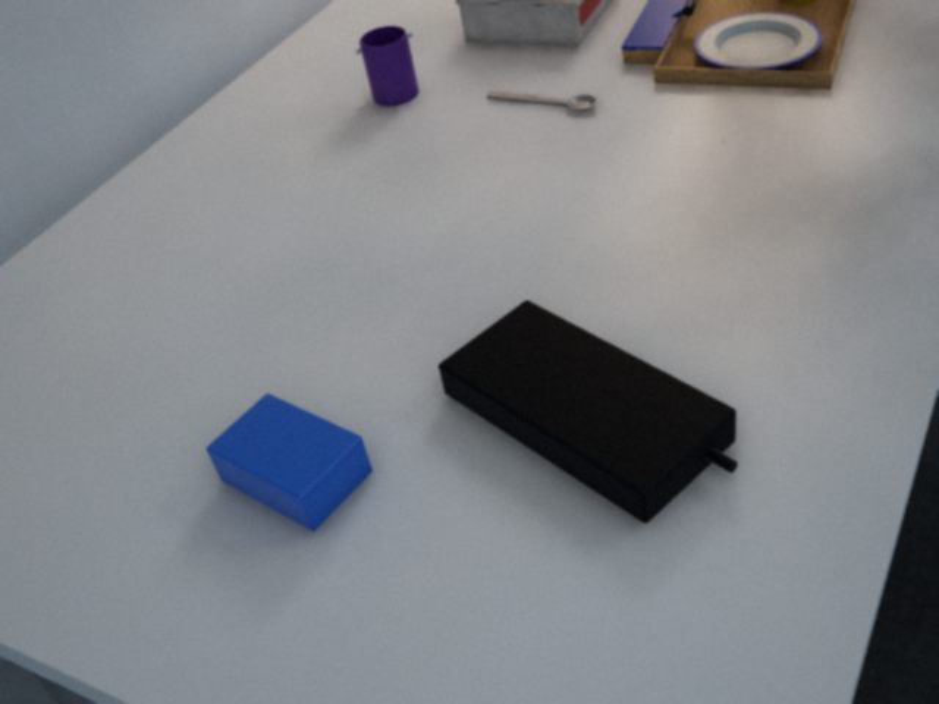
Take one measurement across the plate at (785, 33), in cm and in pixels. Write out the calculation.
Actual size ≈ 12.4 cm
Edges: (694, 41), (823, 41)
Size in pixels = 823 − 694 = 129 px
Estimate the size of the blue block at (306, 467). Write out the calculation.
Actual size ≈ 9.6 cm
Edges: (230, 425), (351, 492)
Size in pixels = √((351 − 230)² + (492 − 425)²) = 138 px
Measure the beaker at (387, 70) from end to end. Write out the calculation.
Actual size ≈ 8.3 cm
Edges: (381, 26), (392, 106)
Size in pixels = √((392 − 381)² + (106 − 26)²) = 81 px
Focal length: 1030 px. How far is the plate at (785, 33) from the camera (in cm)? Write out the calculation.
Depth = focal length × actual size / size in pixels = 1030 × 12.4 / 129 = 99.0 cm
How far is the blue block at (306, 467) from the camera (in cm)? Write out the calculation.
Depth = focal length × actual size / size in pixels = 1030 × 9.6 / 138 = 71.7 cm
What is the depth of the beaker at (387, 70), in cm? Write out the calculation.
Depth = focal length × actual size / size in pixels = 1030 × 8.3 / 81 = 105.5 cm
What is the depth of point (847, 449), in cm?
64.3
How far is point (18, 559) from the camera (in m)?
0.685
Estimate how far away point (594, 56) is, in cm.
109.1
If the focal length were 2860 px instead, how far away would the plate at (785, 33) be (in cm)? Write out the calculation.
Depth = focal length × actual size / size in pixels = 2860 × 12.4 / 129 = 274.9 cm
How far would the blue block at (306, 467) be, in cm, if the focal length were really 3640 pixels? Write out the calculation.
Depth = focal length × actual size / size in pixels = 3640 × 9.6 / 138 = 253.2 cm
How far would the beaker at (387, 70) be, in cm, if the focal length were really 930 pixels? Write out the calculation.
Depth = focal length × actual size / size in pixels = 930 × 8.3 / 81 = 95.3 cm
